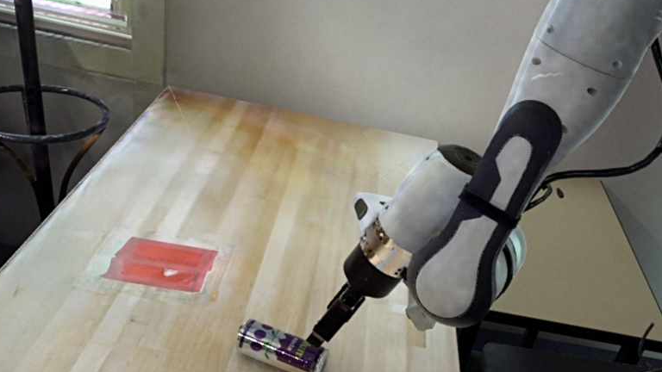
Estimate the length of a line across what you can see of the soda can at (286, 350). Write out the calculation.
Physical size ≈ 14.1 cm
Endpoints: (237, 331), (324, 366)
Size in the image = √((324 − 237)² + (366 − 331)²) = 94 px
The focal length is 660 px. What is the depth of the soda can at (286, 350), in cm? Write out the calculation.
Distance from the camera = focal length × physical size ÷ size in the image = 660 × 14.1 ÷ 94 = 99.0 cm
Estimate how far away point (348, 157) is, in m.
1.664
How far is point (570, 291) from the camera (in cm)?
137.7
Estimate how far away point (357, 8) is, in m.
1.692
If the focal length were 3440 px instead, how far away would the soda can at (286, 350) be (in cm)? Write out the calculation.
Distance from the camera = focal length × physical size ÷ size in the image = 3440 × 14.1 ÷ 94 = 516.0 cm
